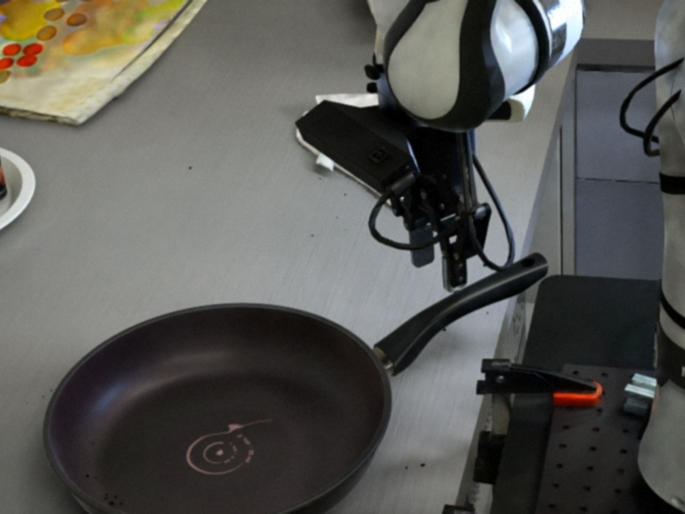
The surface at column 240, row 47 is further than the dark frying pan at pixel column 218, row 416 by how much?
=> roughly 0.61m
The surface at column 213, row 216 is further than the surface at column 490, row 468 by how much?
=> roughly 0.34m
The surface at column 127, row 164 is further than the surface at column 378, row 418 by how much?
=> roughly 0.46m
